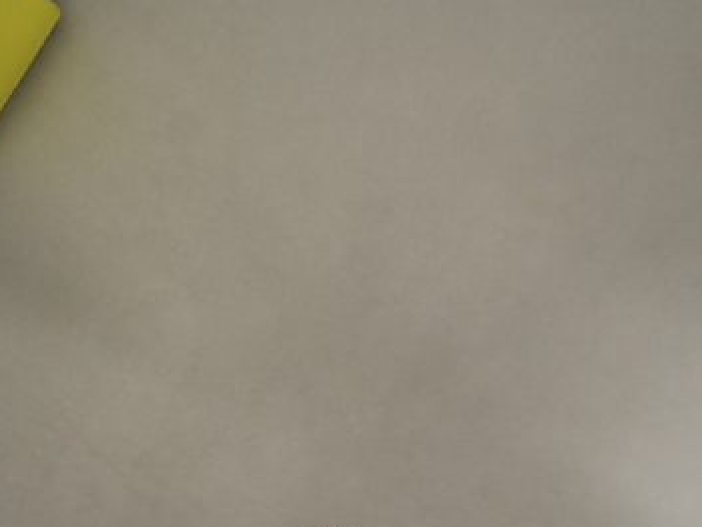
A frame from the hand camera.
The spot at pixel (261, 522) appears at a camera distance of 0.154 metres.
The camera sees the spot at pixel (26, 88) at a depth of 0.122 metres.
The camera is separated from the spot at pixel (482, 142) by 0.135 metres.
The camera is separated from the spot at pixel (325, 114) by 0.130 metres.
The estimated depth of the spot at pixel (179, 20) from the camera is 0.122 metres.
